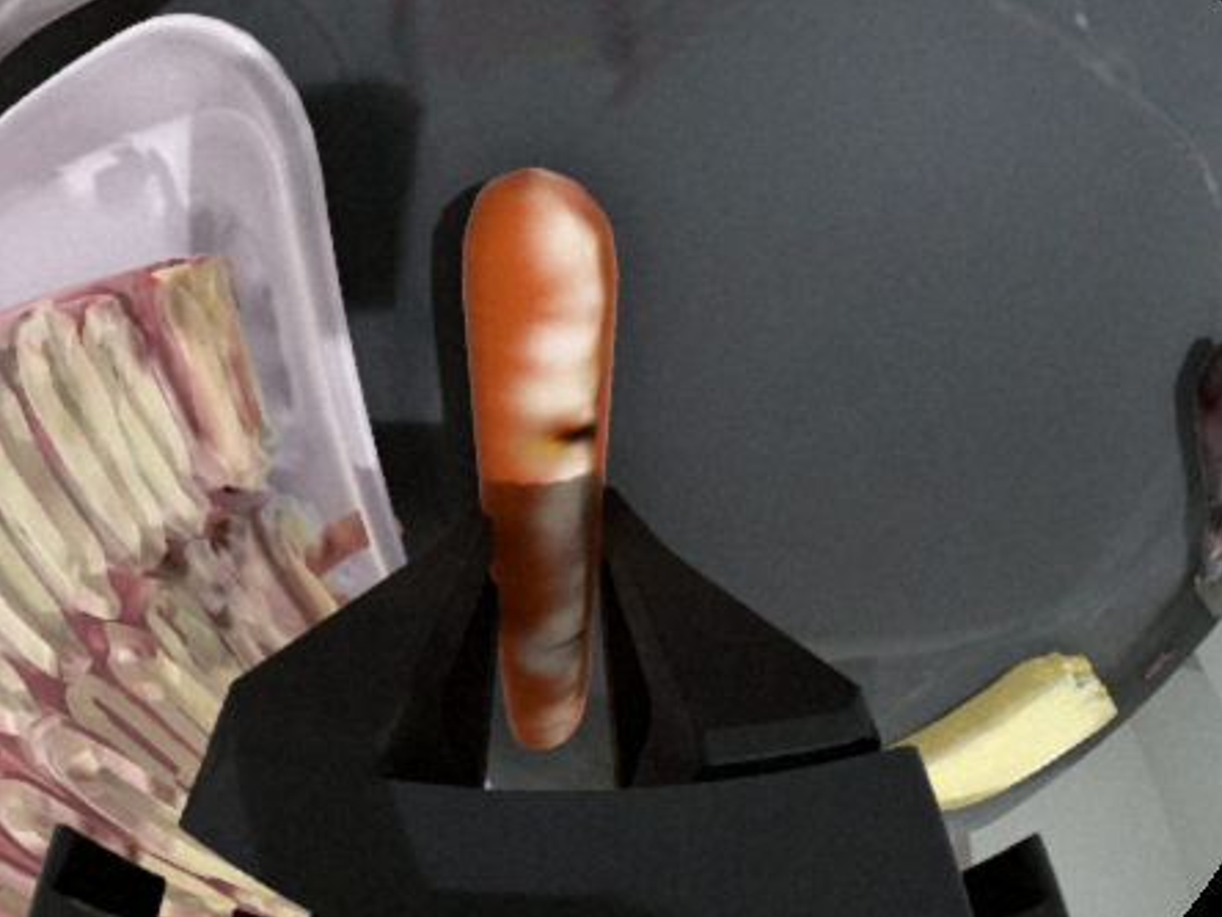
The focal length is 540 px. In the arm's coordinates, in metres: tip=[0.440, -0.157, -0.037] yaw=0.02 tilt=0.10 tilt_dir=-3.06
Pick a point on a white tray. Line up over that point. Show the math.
White tray: pixel (202, 147)
Spot straight below the gripper: (554, 487)
Error right in the image ≈ -0.072 m
Error up in the image ≈ 0.081 m
Image right, in the arm's axes = (cos(yaw), sin(yaw)) = (cos(0.02), sin(0.02)) = (1.000, 0.020)
Image up, in the arm's axes = (-sin(yaw), cos(yaw)) = (-0.020, 1.000)
Move = error right × image right + error up × image up = -0.072 × (1.000, 0.020) + 0.081 × (-0.020, 1.000) = (-0.074, 0.080) m
Goal = tip + move = (0.440, -0.157) + (-0.074, 0.080) = (0.366, -0.077) m
Length of the move = √((-0.074)² + 0.080²) = 0.109 m
Already lined up (within 0.02 m)? 0.109 ≥ 0.02, so no
